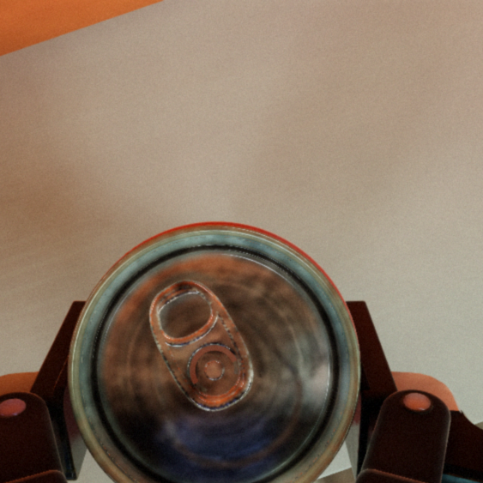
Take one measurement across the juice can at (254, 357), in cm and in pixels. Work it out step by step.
Actual span ≈ 5.3 cm
Endpoints: (68, 357), (360, 357)
Apparent span = 360 − 68 = 292 px
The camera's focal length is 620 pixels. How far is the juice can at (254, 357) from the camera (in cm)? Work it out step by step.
Depth = focal length × actual span ÷ apparent span = 620 × 5.3 ÷ 292 = 11.3 cm
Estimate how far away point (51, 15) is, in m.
0.24
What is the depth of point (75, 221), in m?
0.25
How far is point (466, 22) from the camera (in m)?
0.25
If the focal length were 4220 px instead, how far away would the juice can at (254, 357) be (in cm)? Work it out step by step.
Depth = focal length × actual span ÷ apparent span = 4220 × 5.3 ÷ 292 = 76.6 cm
